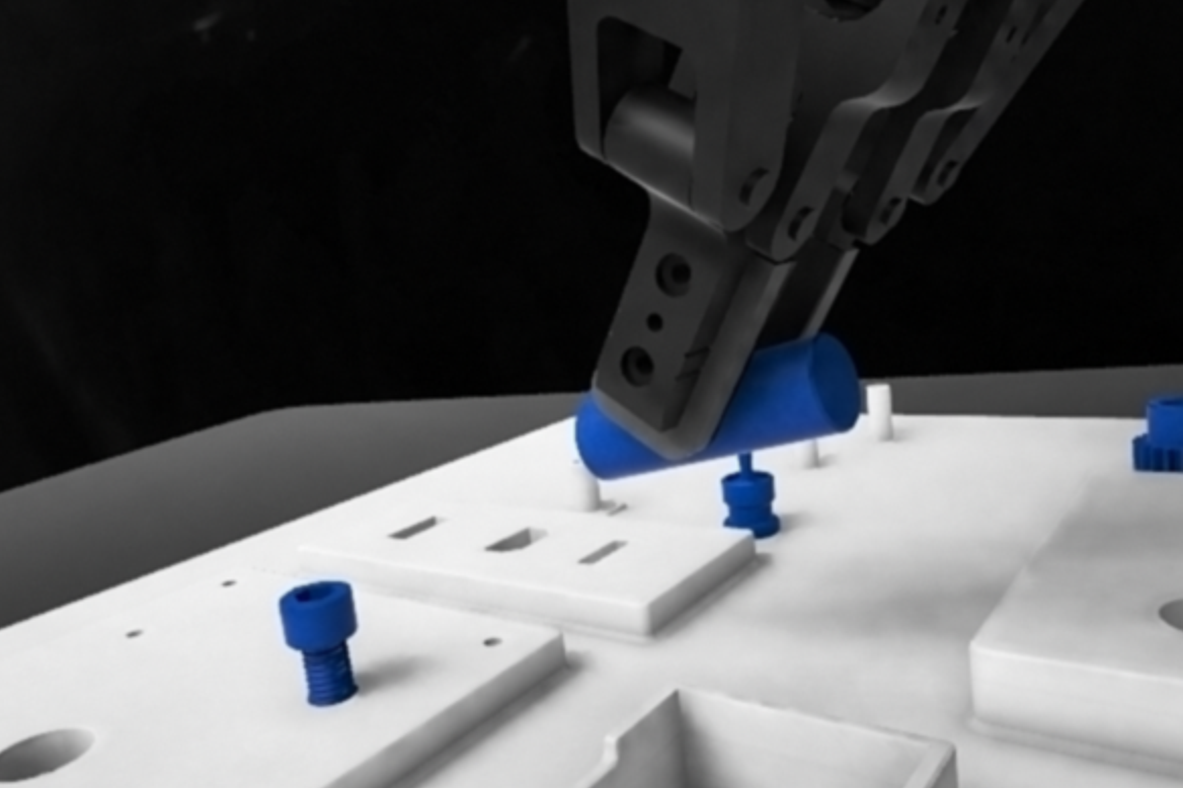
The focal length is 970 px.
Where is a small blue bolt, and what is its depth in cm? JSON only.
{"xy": [325, 645], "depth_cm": 16.6}
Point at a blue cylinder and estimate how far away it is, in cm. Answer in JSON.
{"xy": [776, 414], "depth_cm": 15.0}
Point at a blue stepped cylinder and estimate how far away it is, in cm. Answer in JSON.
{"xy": [756, 501], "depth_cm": 24.9}
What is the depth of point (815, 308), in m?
0.16
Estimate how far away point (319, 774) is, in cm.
14.7
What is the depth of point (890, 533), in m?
0.24
